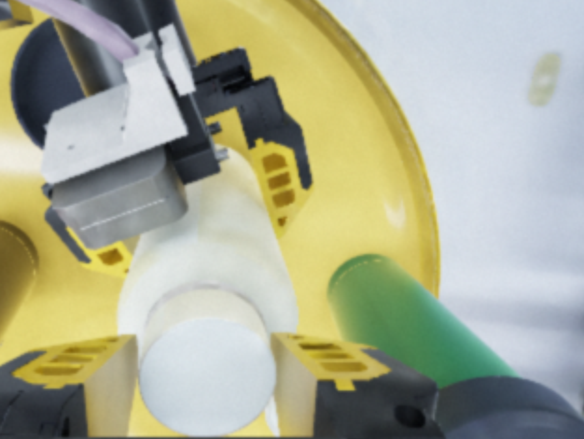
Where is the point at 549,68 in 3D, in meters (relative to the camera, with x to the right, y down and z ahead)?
(0.600, -0.364, 1.303)

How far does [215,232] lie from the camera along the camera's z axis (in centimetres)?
18.6

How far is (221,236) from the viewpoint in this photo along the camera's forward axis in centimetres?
18.4

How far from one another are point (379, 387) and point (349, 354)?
0.092 ft

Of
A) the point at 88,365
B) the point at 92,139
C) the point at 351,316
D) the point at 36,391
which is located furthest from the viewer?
the point at 351,316

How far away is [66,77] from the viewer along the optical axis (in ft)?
0.981

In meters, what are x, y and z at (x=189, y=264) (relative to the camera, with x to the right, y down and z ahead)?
(-0.037, 0.016, 0.176)

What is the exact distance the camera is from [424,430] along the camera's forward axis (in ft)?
0.332

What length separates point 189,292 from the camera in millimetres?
168

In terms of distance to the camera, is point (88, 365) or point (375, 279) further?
point (375, 279)

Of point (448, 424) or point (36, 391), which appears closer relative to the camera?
point (36, 391)

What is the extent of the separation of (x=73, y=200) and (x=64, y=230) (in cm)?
8.5

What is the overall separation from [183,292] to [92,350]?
1.51 inches

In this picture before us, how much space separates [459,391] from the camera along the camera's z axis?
0.233 m

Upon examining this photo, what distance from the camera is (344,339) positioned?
347 millimetres

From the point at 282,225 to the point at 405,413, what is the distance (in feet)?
0.532

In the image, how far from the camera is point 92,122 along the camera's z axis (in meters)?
0.170
